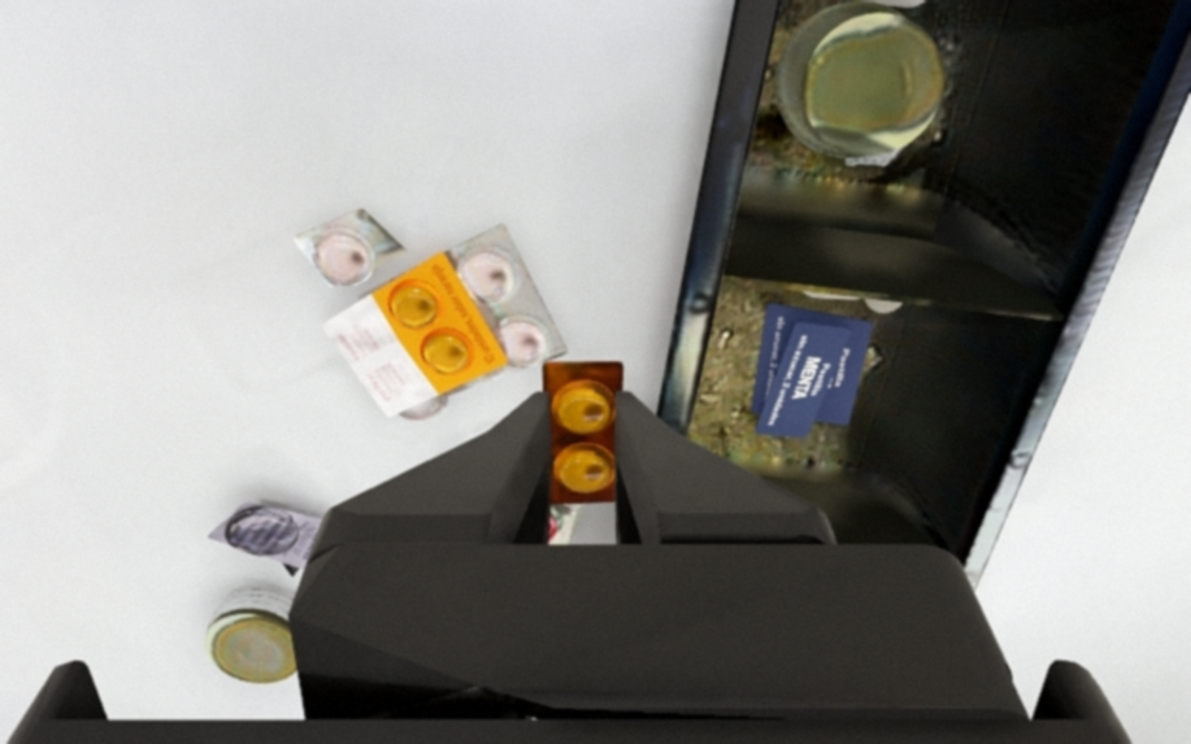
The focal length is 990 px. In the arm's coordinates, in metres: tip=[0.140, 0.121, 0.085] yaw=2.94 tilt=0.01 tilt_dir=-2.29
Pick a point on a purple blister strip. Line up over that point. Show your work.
Purple blister strip: at (275, 524)
Where the gripper would land: (584, 295)
Offset right in the picture ≈ -0.080 m
Offset up in the picture ≈ -0.060 m
Picture right, in the arm's axes = (cos(yaw), sin(yaw)) = (cos(2.94), sin(2.94)) = (-0.980, 0.200)
Picture up, in the arm's axes = (-sin(yaw), cos(yaw)) = (-0.200, -0.980)
Move = offset right · picture right + offset up · picture up = -0.080 · (-0.980, 0.200) + (-0.060) · (-0.200, -0.980) = (0.090, 0.043) m
Target = tip + move = (0.140, 0.121) + (0.090, 0.043) = (0.230, 0.164) m
Length of the move = √(0.090² + 0.043²) = 0.100 m
Lined up before the move (within 0.02 m)? 0.100 ≥ 0.02, so no
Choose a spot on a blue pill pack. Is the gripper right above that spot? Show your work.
Blue pill pack: at (807, 392)
Where the gripper would land: (584, 295)
Offset right in the picture ≈ 0.052 m
Offset up in the picture ≈ -0.022 m
Picture right, in the arm's axes = (cos(yaw), sin(yaw)) = (cos(2.94), sin(2.94)) = (-0.980, 0.200)
Picture up, in the arm's axes = (-sin(yaw), cos(yaw)) = (-0.200, -0.980)
Move = offset right · picture right + offset up · picture up = 0.052 · (-0.980, 0.200) + (-0.022) · (-0.200, -0.980) = (-0.047, 0.032) m
Target = tip + move = (0.140, 0.121) + (-0.047, 0.032) = (0.093, 0.153) m
Length of the move = √((-0.047)² + 0.032²) = 0.057 m
Lined up (within 0.02 m)? 0.057 ≥ 0.02, so no
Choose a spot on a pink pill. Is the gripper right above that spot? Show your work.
Pink pill: at (354, 256)
Where the gripper would land: (584, 295)
Offset right in the picture ≈ -0.051 m
Offset up in the picture ≈ 0.012 m
Picture right, in the arm's axes = (cos(yaw), sin(yaw)) = (cos(2.94), sin(2.94)) = (-0.980, 0.200)
Picture up, in the arm's axes = (-sin(yaw), cos(yaw)) = (-0.200, -0.980)
Move = offset right · picture right + offset up · picture up = -0.051 · (-0.980, 0.200) + 0.012 · (-0.200, -0.980) = (0.048, -0.022) m
Target = tip + move = (0.140, 0.121) + (0.048, -0.022) = (0.188, 0.099) m
Length of the move = √(0.048² + (-0.022)²) = 0.053 m
Lined up (within 0.02 m)? 0.053 ≥ 0.02, so no
